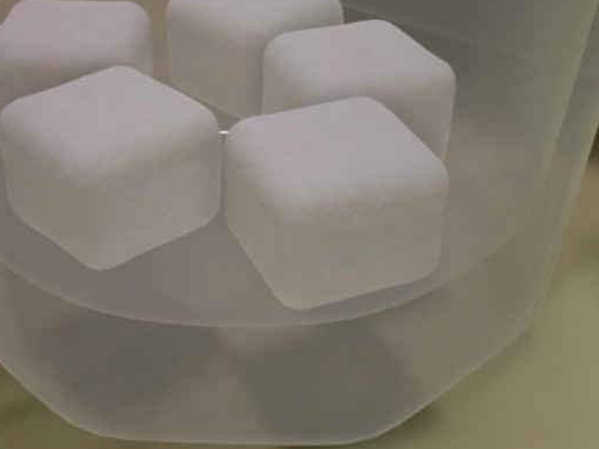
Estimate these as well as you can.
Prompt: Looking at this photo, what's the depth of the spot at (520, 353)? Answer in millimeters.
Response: ~104 mm.

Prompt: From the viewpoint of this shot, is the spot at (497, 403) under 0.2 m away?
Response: Yep.

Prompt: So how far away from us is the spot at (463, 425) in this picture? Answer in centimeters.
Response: ~9.5 cm.

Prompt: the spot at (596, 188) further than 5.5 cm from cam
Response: Yep.

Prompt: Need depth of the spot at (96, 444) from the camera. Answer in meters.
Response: ~0.092 m.

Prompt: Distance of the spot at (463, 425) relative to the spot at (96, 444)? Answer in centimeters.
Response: ~3.5 cm.

